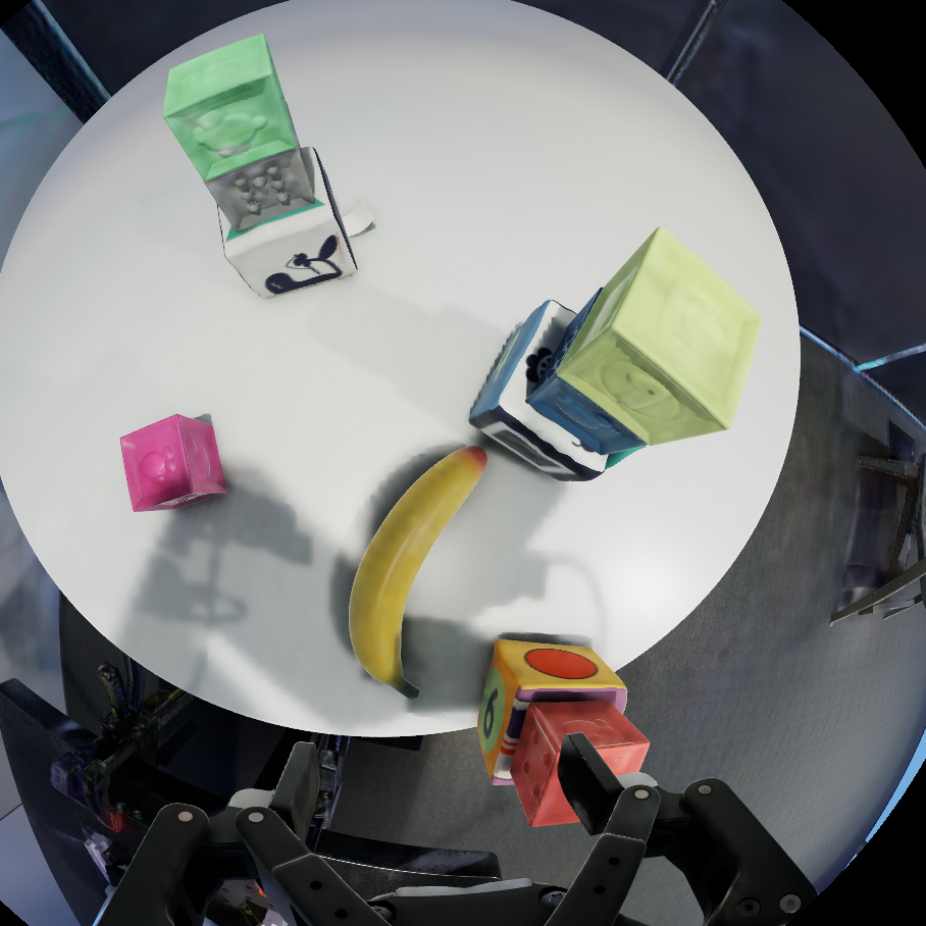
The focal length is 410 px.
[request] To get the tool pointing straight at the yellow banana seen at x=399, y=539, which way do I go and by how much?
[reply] Left 0.017 m, up 0.064 m
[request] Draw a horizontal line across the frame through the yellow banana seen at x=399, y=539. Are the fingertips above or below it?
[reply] Below
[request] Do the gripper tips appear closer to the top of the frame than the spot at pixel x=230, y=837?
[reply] Yes
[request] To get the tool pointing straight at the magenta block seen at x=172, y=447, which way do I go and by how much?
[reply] Left 0.167 m, up 0.122 m
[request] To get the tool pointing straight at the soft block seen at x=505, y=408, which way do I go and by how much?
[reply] Right 0.039 m, up 0.138 m
